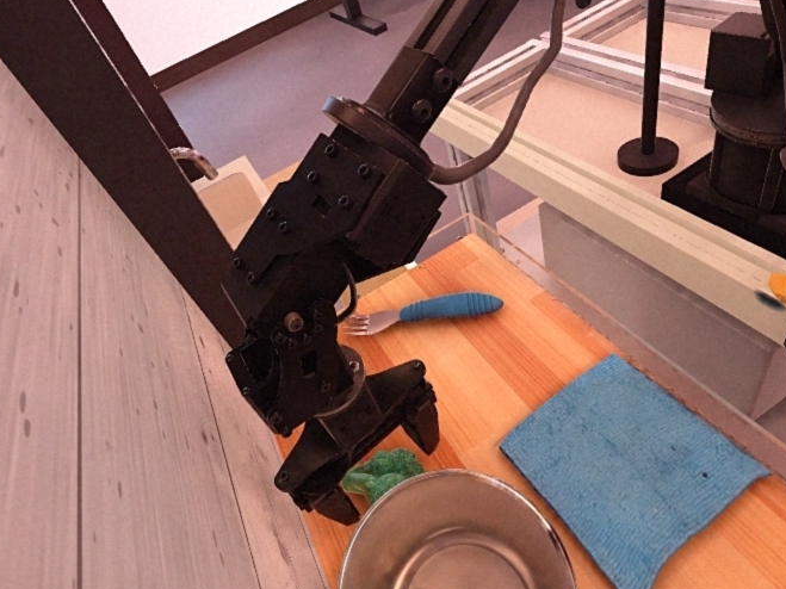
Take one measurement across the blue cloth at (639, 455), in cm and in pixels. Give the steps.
Actual size ≈ 10.7 cm
Endpoints: (567, 526), (688, 407)
Apparent size = sqrt((688 - 567)^2 + (526 - 407)^2) = 170 px
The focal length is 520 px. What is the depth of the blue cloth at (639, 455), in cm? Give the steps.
Depth = focal length * actual size / apparent size = 520 * 10.7 / 170 = 32.7 cm
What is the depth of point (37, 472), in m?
0.122
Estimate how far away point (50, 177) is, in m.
0.243
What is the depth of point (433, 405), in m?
0.297
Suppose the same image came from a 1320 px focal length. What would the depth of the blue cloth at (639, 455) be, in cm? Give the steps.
Depth = focal length * actual size / apparent size = 1320 * 10.7 / 170 = 83.1 cm
